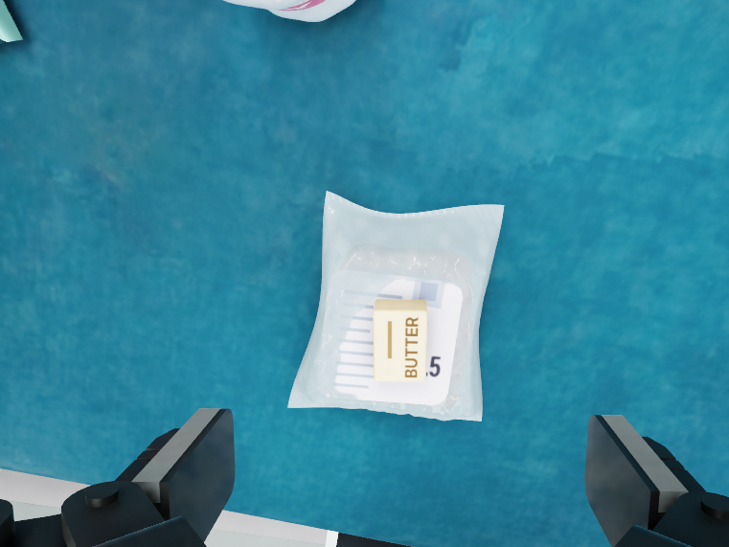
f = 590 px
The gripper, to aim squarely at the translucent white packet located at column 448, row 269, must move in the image up.
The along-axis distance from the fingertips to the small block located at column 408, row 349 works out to 0.137 meters.
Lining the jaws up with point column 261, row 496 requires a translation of 0.098 meters left and 0.139 meters down.
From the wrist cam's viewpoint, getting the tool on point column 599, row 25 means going up.
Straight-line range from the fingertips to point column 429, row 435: 0.222 meters.
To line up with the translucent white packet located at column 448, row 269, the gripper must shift right.
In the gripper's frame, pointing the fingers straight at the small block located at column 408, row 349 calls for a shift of 0.002 meters left and 0.018 meters down.
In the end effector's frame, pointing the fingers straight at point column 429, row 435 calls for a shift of 0.010 meters right and 0.092 meters down.
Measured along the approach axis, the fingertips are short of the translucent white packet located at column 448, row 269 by 0.145 meters.
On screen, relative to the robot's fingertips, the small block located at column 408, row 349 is higher.
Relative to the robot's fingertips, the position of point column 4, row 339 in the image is higher.
